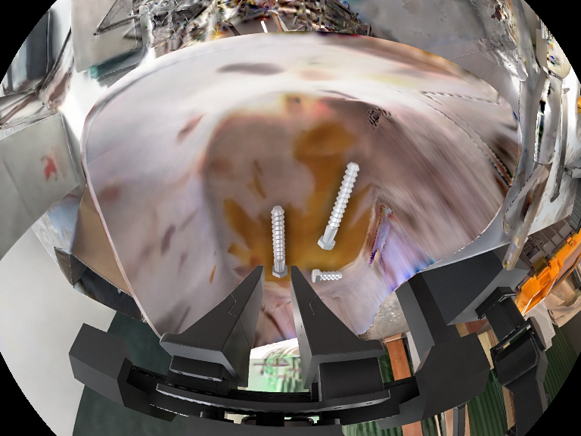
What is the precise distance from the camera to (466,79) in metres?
0.025

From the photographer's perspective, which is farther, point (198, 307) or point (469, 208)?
point (198, 307)

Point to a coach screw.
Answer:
(349, 179)

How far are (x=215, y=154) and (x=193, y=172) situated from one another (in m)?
0.016

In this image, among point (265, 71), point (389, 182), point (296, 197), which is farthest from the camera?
point (296, 197)

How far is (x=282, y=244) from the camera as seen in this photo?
0.461 feet

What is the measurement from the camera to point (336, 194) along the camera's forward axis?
13.0 cm

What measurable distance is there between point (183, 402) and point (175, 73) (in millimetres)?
113

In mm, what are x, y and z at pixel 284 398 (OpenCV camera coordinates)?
(-3, 75, 70)

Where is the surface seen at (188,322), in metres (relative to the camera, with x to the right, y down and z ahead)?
(-0.061, 0.063, 0.112)

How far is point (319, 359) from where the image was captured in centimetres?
6.8

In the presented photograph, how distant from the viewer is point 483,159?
51 mm

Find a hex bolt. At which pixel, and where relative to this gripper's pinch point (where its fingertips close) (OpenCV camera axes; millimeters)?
(277, 228), offset (0, -27, -7)

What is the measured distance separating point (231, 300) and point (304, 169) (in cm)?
7.9

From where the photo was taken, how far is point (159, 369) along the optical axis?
41.5cm

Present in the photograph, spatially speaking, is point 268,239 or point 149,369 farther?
point 149,369

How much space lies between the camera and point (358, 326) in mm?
162

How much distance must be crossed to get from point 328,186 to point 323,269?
0.071m

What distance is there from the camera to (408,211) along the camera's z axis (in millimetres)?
107
